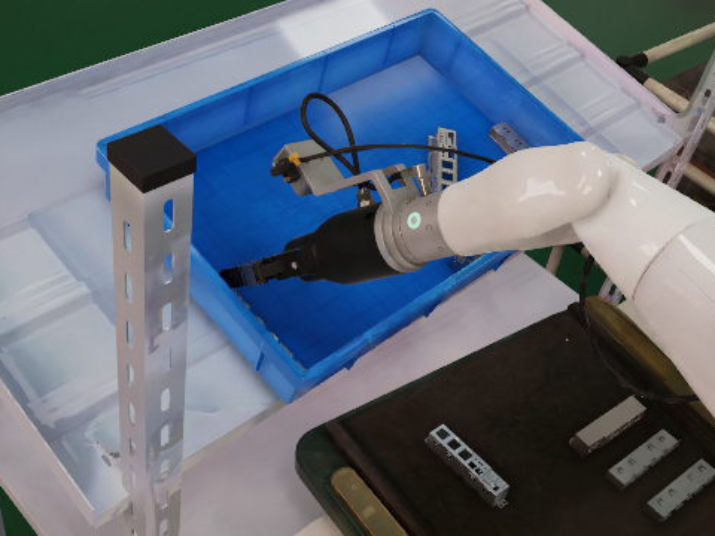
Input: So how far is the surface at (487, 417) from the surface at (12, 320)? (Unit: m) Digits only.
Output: 0.66
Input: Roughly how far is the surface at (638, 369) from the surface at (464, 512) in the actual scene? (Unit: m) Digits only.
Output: 0.39
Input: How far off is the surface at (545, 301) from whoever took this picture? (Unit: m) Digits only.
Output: 1.67
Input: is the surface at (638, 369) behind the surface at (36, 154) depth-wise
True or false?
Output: True
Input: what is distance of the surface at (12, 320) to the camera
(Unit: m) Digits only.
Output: 0.96
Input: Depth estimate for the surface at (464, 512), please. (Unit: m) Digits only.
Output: 1.19
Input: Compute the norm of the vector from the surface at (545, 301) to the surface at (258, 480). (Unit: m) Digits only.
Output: 0.64
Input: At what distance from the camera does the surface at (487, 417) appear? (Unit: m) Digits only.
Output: 1.31
